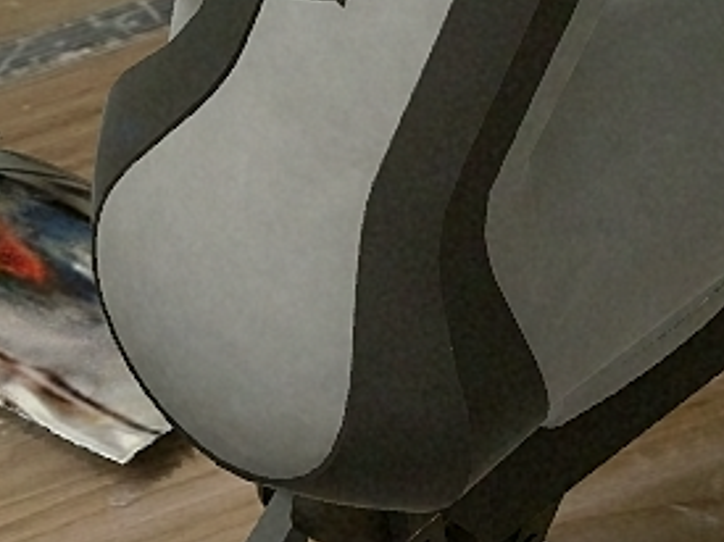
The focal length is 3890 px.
**What's the depth to pixel (175, 380)?
A: 71.7 cm B: 45.4 cm C: 113.3 cm D: 179.1 cm**
A

**How far does pixel (406, 359) lie from the point of view of this shot?
A: 36.7 cm B: 10.5 cm C: 19.6 cm D: 68.7 cm**
D

**Where along the depth axis is pixel (67, 14), counting from the camera?
A: 67.7 cm B: 125.0 cm**
B

**Estimate depth: pixel (61, 172).
A: 56.6 cm B: 116.3 cm**
B

**Which is farther out, pixel (641, 101) or pixel (541, 445)?
A: pixel (641, 101) B: pixel (541, 445)**
B

**Judge whether pixel (554, 259) lies more than 30 cm away from the camera.
A: Yes B: No**
A

